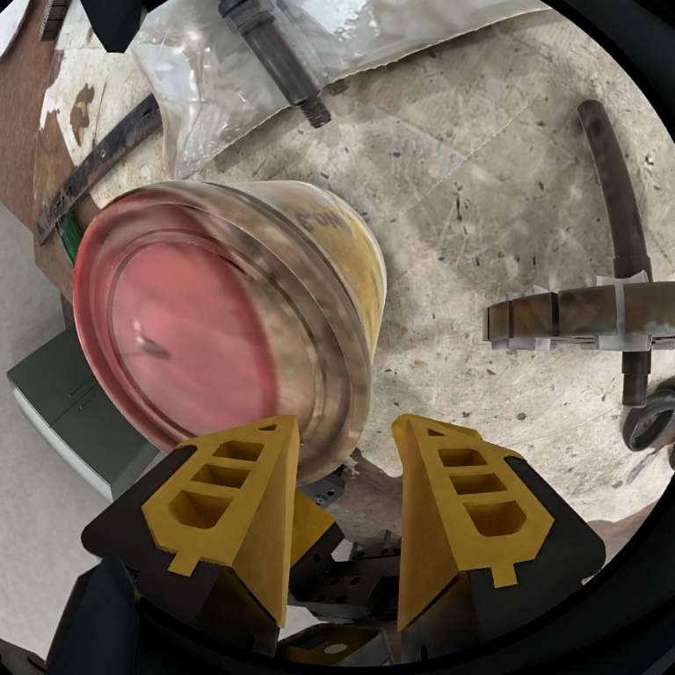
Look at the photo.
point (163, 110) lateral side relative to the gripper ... left
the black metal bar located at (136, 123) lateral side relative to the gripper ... left
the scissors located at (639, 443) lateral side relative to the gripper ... right
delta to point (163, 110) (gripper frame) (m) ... left by 0.107, up by 0.117, forward by 0.099
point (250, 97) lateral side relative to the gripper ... left
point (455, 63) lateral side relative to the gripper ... right
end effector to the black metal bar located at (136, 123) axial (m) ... 0.154
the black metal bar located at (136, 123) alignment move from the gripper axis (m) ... left by 0.169, up by 0.127
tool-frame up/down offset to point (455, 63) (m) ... up by 0.141
